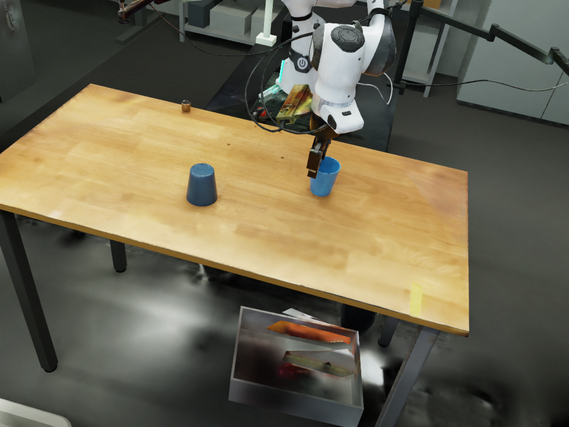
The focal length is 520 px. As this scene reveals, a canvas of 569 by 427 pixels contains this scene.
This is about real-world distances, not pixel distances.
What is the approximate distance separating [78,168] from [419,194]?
890 millimetres

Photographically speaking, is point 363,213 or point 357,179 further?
point 357,179

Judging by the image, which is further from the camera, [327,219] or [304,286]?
[327,219]

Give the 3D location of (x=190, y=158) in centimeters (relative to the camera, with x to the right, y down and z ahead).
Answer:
(-25.5, -15.0, 141.8)

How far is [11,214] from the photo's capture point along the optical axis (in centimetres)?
132.7

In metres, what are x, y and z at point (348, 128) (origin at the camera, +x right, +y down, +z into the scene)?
(0.132, -0.176, 1.082)

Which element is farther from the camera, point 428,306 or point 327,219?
point 327,219

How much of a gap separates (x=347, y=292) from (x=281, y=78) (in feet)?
2.91

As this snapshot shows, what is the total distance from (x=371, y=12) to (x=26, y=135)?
0.96 m

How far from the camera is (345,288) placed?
3.672ft

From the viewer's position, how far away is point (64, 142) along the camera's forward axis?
1.41 metres

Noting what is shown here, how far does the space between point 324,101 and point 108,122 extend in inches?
28.59

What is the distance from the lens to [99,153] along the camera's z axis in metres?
1.39

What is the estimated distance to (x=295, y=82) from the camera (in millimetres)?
1687

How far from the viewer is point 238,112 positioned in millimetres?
1695

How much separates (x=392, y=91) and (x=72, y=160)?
1.15 m

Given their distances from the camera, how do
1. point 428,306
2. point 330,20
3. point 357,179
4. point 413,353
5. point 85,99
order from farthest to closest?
point 330,20 > point 85,99 > point 357,179 > point 413,353 > point 428,306

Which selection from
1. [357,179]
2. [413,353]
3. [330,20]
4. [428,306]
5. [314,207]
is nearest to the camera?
[428,306]

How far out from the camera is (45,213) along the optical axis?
119.4cm

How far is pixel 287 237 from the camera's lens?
1.22m

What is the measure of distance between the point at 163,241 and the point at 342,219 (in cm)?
43.2

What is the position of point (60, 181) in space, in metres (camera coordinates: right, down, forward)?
(-0.549, -0.078, 1.286)

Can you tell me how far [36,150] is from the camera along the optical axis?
4.498 ft
